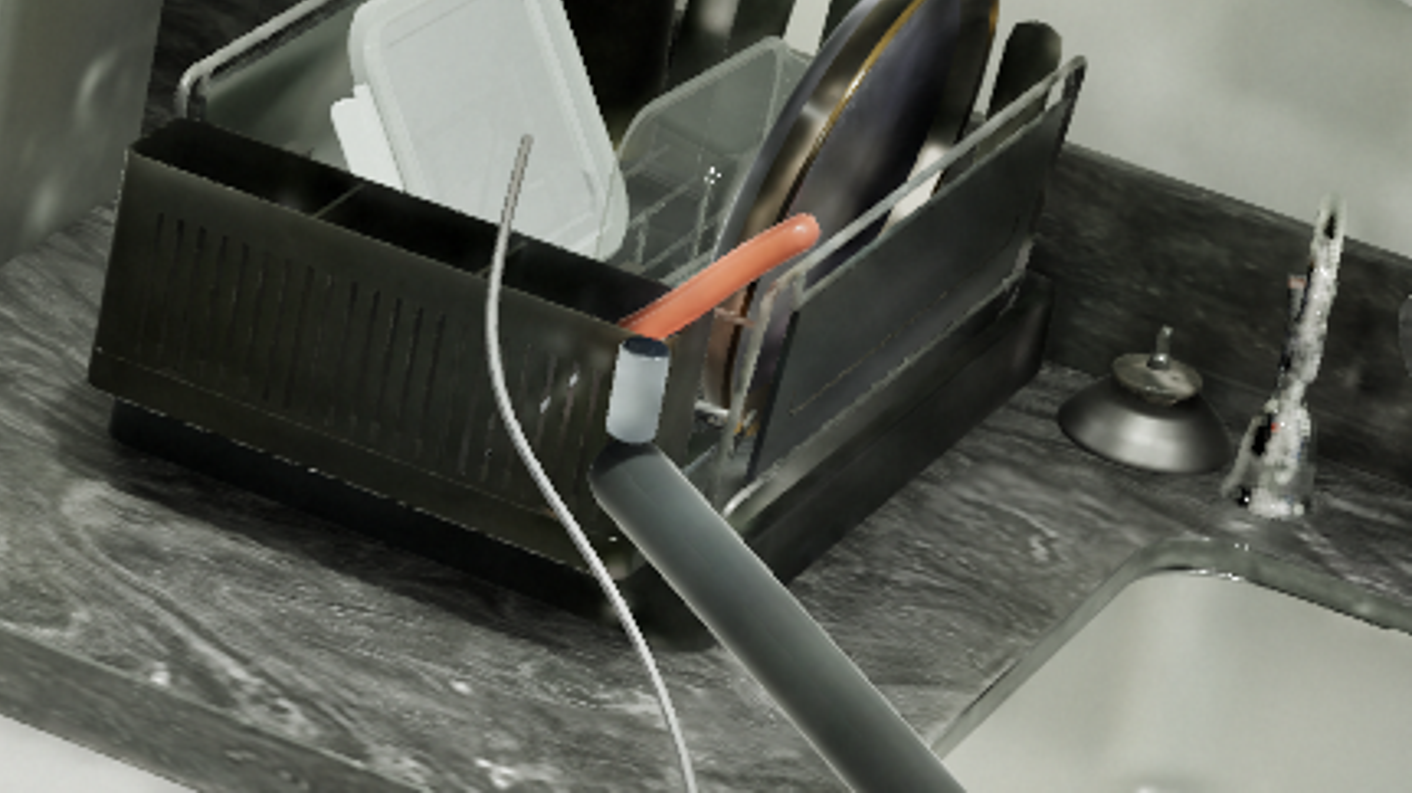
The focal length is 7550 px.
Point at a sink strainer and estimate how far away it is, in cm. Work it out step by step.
Position in the image: (1164, 391)
Edges: (1110, 370), (1173, 474)
Apparent span = √((1173 − 1110)² + (474 − 370)²) = 122 px
Physical span ≈ 5.6 cm
Distance = focal length × physical span ÷ apparent span = 7550 × 5.6 ÷ 122 = 346.6 cm
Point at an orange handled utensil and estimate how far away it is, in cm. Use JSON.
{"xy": [656, 319], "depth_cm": 308.2}
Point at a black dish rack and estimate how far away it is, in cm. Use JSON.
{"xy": [974, 326], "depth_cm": 348.6}
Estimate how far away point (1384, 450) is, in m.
3.43
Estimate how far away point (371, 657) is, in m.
3.09
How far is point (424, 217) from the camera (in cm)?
314.5
